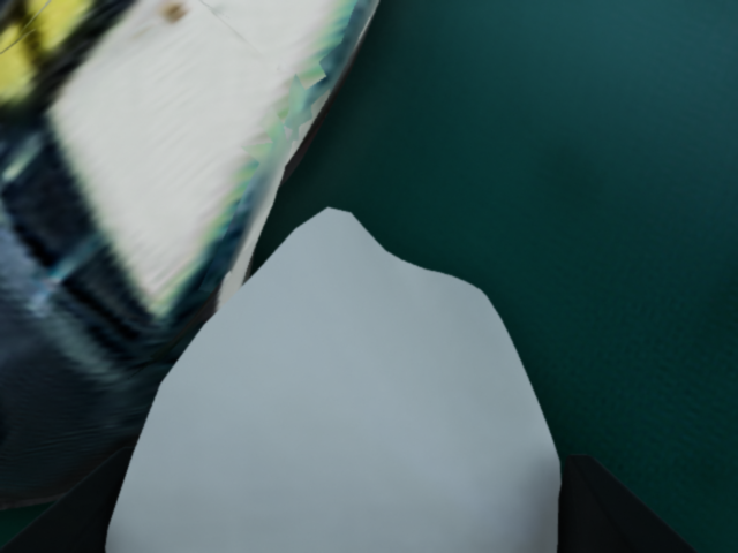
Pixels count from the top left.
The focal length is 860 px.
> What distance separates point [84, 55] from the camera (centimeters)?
10.8cm
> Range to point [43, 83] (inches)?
4.2in
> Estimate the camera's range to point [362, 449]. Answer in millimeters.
92mm
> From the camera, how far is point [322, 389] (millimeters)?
91mm
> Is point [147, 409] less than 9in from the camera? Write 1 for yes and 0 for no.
1
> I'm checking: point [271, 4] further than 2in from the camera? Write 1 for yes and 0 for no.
1
